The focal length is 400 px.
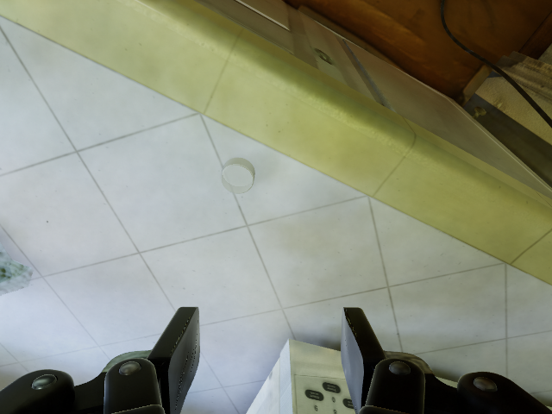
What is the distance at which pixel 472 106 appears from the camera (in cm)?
113.0

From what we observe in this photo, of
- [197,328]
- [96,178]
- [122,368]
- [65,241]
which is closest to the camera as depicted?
[122,368]

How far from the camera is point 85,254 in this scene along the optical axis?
37.5 cm

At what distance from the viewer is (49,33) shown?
0.272 m

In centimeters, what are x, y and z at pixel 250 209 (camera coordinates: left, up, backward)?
(2.2, -0.2, -34.4)

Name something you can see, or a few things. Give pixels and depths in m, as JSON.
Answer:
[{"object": "short white cylinder", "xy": [240, 181], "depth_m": 0.315}]

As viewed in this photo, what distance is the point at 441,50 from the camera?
3.572 feet

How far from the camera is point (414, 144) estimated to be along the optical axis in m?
0.309

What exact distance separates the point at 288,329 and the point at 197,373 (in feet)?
0.436

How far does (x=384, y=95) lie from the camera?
60.7 cm

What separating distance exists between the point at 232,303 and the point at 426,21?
982 millimetres

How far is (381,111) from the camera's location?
1.044ft

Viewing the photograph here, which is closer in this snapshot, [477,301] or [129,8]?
[129,8]

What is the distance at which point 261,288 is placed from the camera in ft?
1.290

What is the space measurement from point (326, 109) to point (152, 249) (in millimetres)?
205

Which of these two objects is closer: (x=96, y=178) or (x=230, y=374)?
(x=96, y=178)

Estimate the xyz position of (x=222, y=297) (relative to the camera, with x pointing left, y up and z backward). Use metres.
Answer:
(0.055, -0.092, -0.401)

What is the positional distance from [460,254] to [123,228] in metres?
0.309
